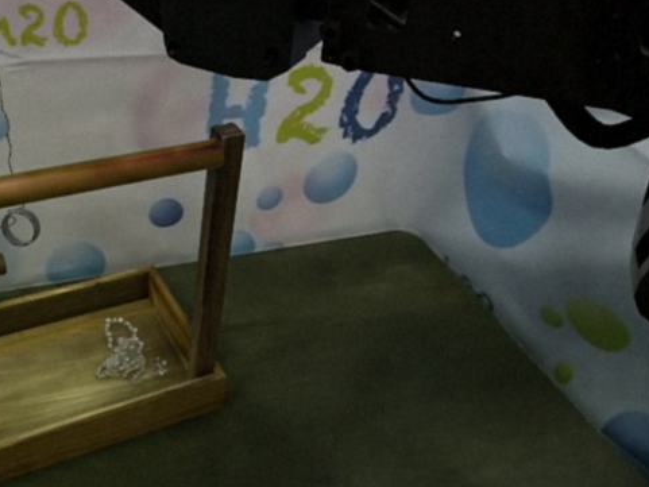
How far do you reckon the surface at 586,55 is from the surface at 167,173 in cm?
27.7
Check: the surface at 495,87 nearer than 8.6 centimeters to camera?
no
Say whether the surface at 43,377 is located less than 30 centimeters from the camera that shot this.
no
Can you tell if the surface at 478,24 is more than 38 centimeters away from the camera?
no
Give the depth of the surface at 167,173 relative to the camera. In cm, please.
39.8
Which is the closer of the two, the surface at 60,412 or the surface at 586,55?
surface at 586,55
Give the 3D distance separating the surface at 478,24 and the surface at 43,377. In cm, please.
48.6
